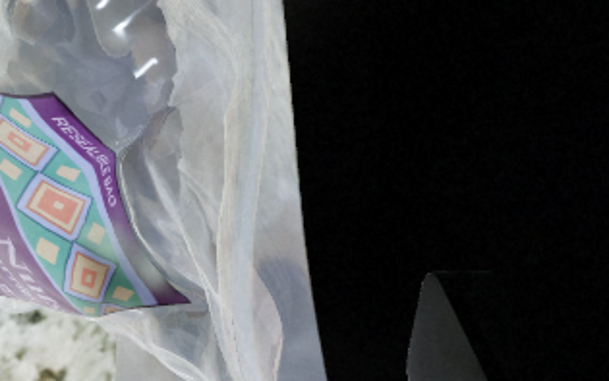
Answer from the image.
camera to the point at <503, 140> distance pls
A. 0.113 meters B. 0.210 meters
A
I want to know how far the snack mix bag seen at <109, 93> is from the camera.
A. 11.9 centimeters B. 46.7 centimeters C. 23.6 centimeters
A
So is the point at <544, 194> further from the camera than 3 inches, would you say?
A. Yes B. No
A
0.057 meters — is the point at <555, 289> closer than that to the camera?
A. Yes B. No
B
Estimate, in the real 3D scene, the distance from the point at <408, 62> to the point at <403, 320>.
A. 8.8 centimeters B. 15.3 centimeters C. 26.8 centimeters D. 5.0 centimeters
D
